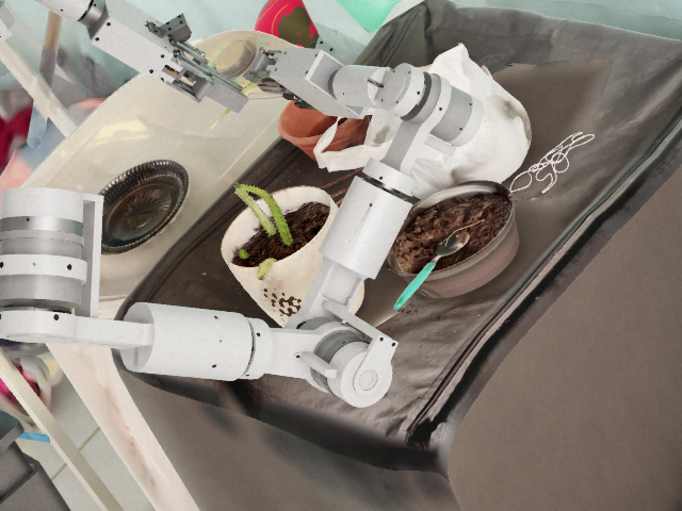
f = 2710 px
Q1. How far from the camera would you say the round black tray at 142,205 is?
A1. Around 12.7 feet.

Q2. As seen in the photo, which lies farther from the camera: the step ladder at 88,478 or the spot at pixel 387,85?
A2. The step ladder at 88,478.

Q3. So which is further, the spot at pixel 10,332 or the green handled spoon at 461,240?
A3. The green handled spoon at 461,240.

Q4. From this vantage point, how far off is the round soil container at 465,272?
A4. Around 10.7 feet.

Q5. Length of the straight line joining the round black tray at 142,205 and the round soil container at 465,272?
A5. Around 2.6 feet.

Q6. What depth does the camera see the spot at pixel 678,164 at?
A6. Around 10.8 feet.

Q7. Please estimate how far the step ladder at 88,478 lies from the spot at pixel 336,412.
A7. Around 5.4 feet.

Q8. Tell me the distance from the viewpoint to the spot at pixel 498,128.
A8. Around 11.1 feet.

